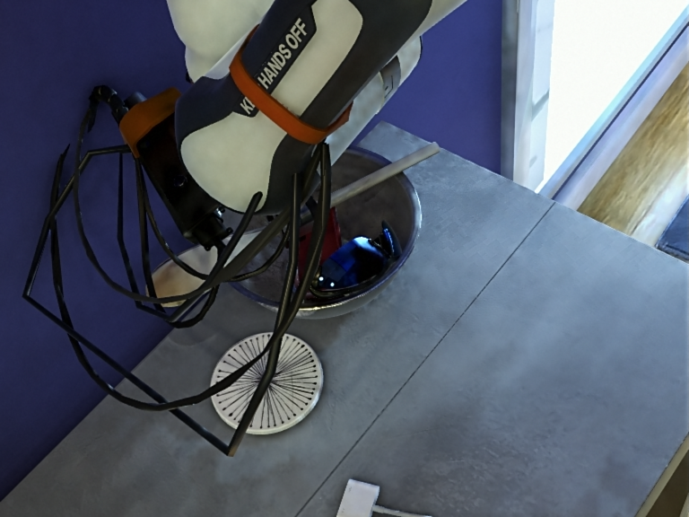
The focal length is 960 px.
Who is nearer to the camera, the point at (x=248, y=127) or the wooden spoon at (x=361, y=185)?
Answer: the point at (x=248, y=127)
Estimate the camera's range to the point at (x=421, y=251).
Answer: about 95.0 centimetres
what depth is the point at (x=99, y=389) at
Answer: about 92.8 centimetres
